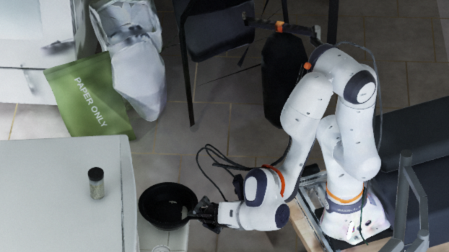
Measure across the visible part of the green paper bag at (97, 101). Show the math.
Real size ~ 25.3 cm
Endpoints: (60, 113), (120, 95)
Size in the image = sqrt((120 - 60)**2 + (113 - 95)**2) = 63 px
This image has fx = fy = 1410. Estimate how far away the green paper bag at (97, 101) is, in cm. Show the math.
Distance from the camera = focal length * real size / size in the image = 1410 * 25.3 / 63 = 566.2 cm
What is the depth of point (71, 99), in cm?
565.7
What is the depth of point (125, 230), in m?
3.849
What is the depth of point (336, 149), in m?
4.205
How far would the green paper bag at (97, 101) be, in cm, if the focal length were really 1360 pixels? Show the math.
Distance from the camera = focal length * real size / size in the image = 1360 * 25.3 / 63 = 546.2 cm
